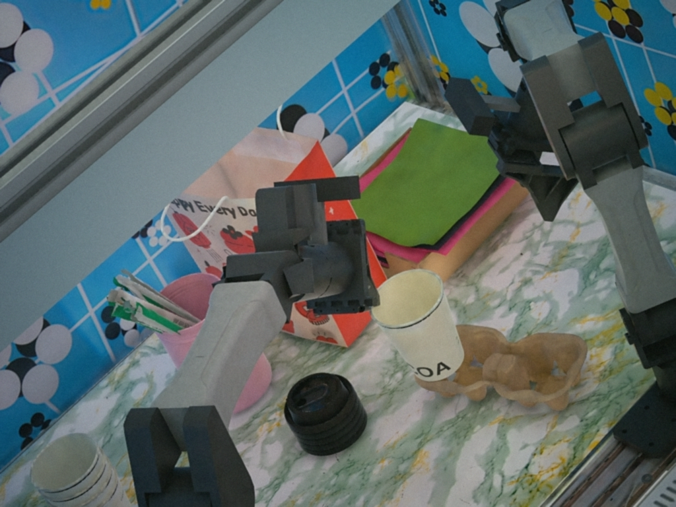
Can you tell how far the black cup lid near (x=333, y=395) is from the camera?
A) 33.0 feet B) 69.7 feet C) 15.6 feet D) 7.4 feet
D
Find the distance between the pink sheet near (x=456, y=238) and the camera.
A) 22.7 feet B) 38.5 feet C) 7.8 feet D) 13.3 feet
C
Which object has the greater depth, pixel (x=264, y=190) or pixel (x=490, y=319)?
A) pixel (x=264, y=190) B) pixel (x=490, y=319)
B
The pink sheet near (x=456, y=238) to the white paper cup near (x=422, y=299), how far?
A) 1.9 feet B) 4.1 feet C) 8.8 feet D) 0.9 feet
D
please estimate depth for the cardboard cup carrier near (x=533, y=350)
A) 10.7 feet B) 15.5 feet C) 7.3 feet D) 22.5 feet
C
Measure the straight-line distance from the black cup lid near (x=333, y=395) to the cardboard cup carrier near (x=533, y=350).
A) 0.4 feet B) 0.8 feet C) 1.6 feet D) 0.2 feet
B
